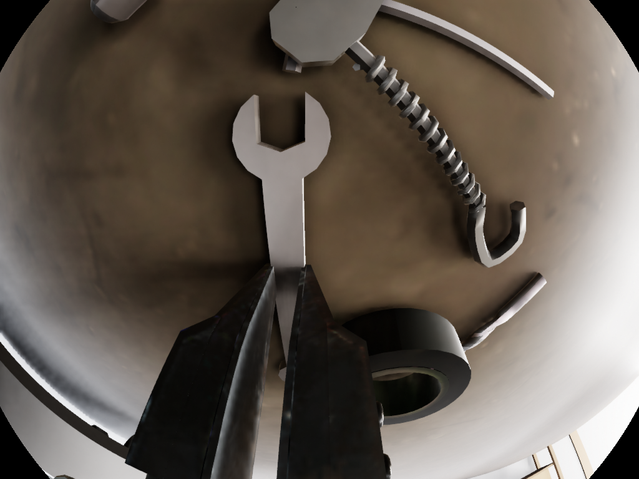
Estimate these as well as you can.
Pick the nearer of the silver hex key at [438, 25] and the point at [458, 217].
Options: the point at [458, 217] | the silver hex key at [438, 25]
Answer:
the silver hex key at [438, 25]
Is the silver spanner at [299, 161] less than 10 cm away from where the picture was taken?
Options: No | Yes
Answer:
Yes
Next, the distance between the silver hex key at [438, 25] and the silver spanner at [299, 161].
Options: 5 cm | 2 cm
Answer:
5 cm
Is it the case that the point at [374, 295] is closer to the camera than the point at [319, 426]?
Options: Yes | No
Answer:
No
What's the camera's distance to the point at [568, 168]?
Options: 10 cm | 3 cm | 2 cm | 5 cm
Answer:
5 cm
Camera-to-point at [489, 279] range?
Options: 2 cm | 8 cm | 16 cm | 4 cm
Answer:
8 cm
